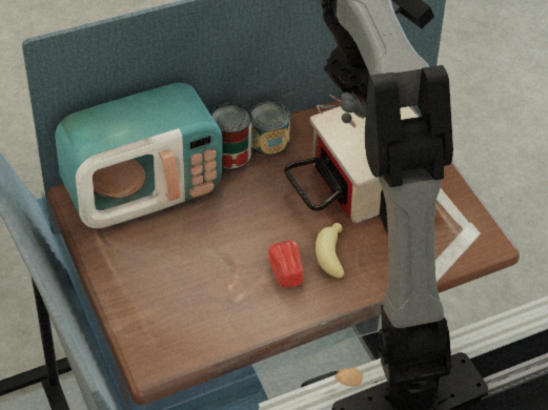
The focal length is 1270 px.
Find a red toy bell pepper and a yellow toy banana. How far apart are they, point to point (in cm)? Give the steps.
Red toy bell pepper: at (280, 257), depth ~ 179.0 cm
Yellow toy banana: at (329, 242), depth ~ 183.3 cm
Offset across the image ~ 7.1 cm
Depth offset = 183.3 - 179.0 = 4.3 cm
Distance = sqrt(offset across the image**2 + depth offset**2) = sqrt(7.1**2 + 4.3**2) = 8.3 cm
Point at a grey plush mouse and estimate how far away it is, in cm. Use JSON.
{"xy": [353, 106], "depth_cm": 181.1}
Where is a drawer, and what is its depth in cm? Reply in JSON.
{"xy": [322, 162], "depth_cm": 191.7}
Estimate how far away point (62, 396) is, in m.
2.410
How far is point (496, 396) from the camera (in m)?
1.719
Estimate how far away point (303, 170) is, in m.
1.968
